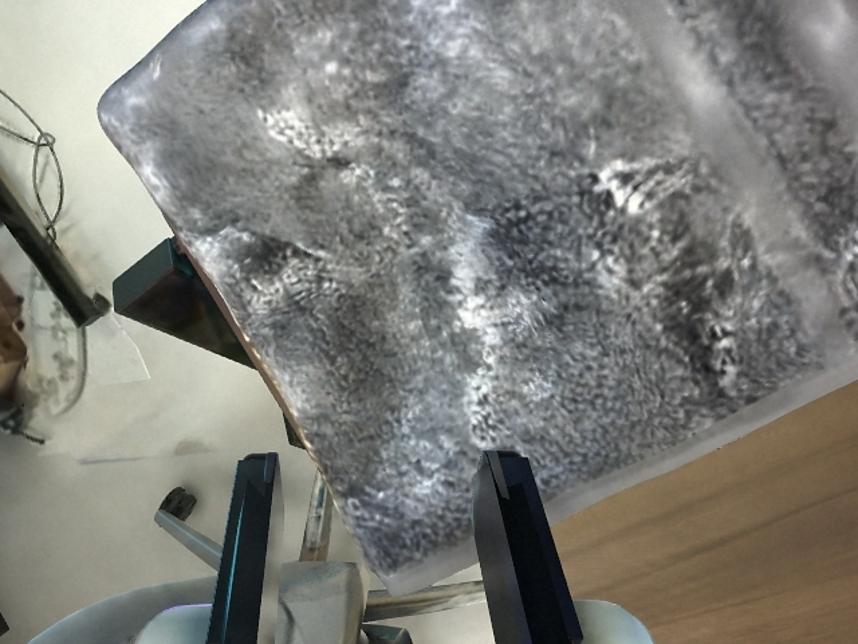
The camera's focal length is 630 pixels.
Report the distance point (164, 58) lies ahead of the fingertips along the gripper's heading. Roughly 10.6 cm.
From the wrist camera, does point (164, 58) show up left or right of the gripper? Left!
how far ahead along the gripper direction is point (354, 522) Close to 2.6 cm.
